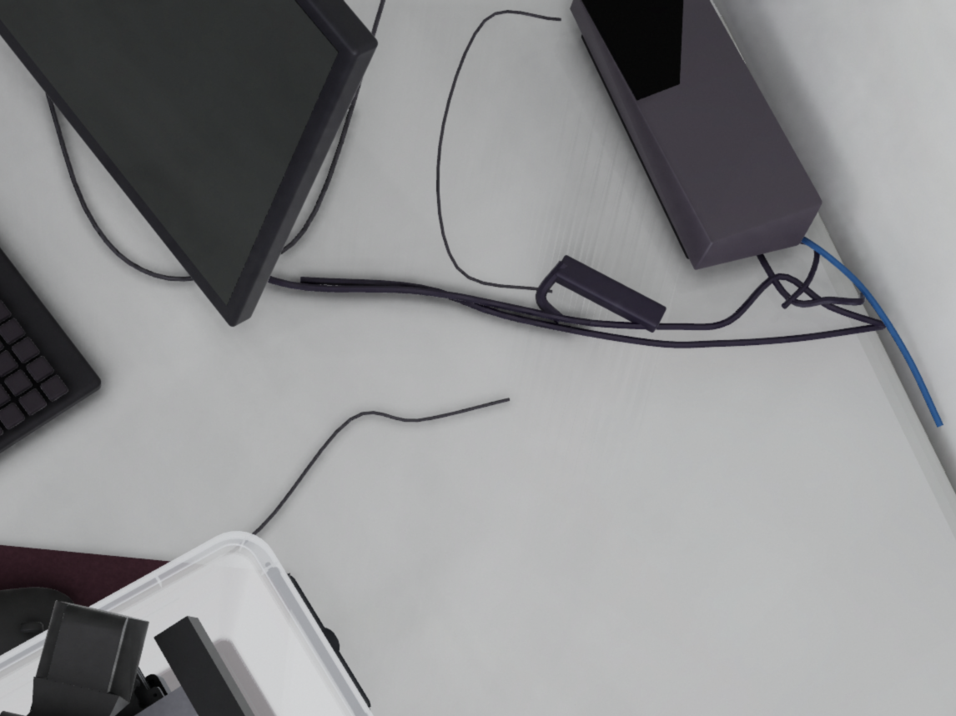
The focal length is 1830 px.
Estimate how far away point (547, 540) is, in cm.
142.8
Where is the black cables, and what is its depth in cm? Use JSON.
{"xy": [410, 290], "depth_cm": 147.6}
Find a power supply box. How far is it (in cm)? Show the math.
Pixel: (734, 194)
Edges: (633, 147), (759, 87)
Apparent size = sqrt((759 - 633)^2 + (147 - 87)^2) = 140 px
Actual size ≈ 11.8 cm
Depth = focal length * actual size / apparent size = 1830 * 11.8 / 140 = 154.2 cm
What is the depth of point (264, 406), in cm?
143.4
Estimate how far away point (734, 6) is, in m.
1.640
